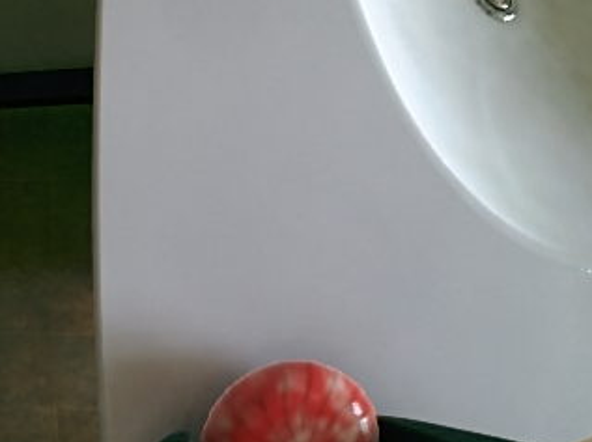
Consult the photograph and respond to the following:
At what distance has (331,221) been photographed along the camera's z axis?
16.4 cm

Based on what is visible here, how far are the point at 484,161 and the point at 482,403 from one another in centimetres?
12.7

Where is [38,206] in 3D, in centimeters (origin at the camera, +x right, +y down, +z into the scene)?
(-54.3, -2.6, 92.7)

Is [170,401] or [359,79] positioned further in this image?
[359,79]

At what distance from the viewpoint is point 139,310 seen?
0.145 m

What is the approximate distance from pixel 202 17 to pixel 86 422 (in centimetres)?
100.3

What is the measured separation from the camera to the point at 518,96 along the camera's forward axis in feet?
1.117

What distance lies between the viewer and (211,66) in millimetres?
158

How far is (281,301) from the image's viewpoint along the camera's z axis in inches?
6.20

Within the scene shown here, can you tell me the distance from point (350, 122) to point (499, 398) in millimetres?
124

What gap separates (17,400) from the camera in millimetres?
881

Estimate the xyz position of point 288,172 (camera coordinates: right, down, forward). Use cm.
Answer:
(-0.2, -1.6, 16.2)

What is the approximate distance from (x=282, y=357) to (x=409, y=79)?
0.166 m

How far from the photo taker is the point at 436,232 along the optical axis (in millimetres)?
175

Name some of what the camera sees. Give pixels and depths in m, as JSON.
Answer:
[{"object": "red round soap", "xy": [290, 420], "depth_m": 0.119}]

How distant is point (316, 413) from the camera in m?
0.122
